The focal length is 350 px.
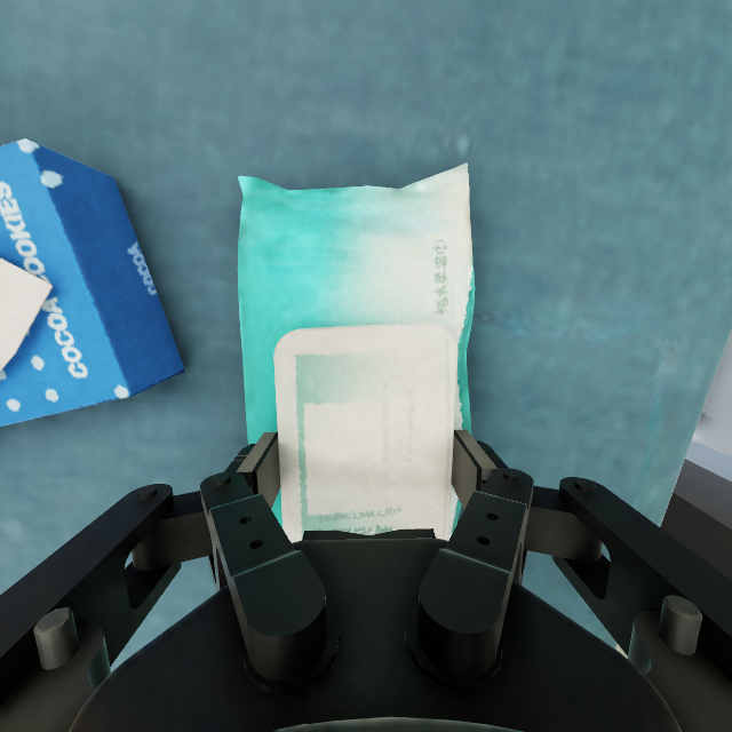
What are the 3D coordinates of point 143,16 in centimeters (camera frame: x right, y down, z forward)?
(-9.7, -15.2, 15.2)

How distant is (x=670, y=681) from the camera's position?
0.182 feet

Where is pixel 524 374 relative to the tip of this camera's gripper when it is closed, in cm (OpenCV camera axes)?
(8.4, -3.2, 3.4)

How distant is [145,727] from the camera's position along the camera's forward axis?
4.5 centimetres

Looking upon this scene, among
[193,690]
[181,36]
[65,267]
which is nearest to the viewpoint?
[193,690]

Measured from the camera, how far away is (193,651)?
0.05 m

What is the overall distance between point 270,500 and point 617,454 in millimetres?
186

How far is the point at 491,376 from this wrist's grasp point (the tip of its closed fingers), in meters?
0.08

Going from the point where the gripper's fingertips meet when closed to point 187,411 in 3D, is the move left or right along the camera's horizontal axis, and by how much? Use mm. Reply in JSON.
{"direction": "left", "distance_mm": 96}

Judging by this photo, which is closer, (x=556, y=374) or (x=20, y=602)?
(x=20, y=602)

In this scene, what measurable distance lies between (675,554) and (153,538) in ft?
0.40

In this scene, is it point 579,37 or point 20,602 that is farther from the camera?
point 579,37

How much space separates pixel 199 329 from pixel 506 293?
157mm

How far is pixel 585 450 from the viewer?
7.58 inches

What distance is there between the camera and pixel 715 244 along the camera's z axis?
0.17 meters

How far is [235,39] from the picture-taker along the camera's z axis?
0.505 feet

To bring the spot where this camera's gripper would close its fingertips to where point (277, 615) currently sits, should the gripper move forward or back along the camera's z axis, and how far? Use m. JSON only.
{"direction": "back", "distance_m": 0.099}

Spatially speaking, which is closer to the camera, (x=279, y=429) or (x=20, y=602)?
(x=20, y=602)

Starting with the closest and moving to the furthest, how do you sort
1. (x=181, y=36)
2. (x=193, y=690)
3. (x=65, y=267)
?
(x=193, y=690) → (x=65, y=267) → (x=181, y=36)

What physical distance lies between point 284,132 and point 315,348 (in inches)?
4.22

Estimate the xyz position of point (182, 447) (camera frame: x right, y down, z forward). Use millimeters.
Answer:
(-100, 45, 191)

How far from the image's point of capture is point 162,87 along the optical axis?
15.7 centimetres

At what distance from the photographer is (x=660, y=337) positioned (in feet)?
0.59

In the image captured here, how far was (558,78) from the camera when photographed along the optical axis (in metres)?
0.16

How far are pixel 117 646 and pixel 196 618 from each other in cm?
3.5

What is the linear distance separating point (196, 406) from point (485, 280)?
16.4cm

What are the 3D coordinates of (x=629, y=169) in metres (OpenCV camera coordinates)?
(0.125, -0.093, 0.165)
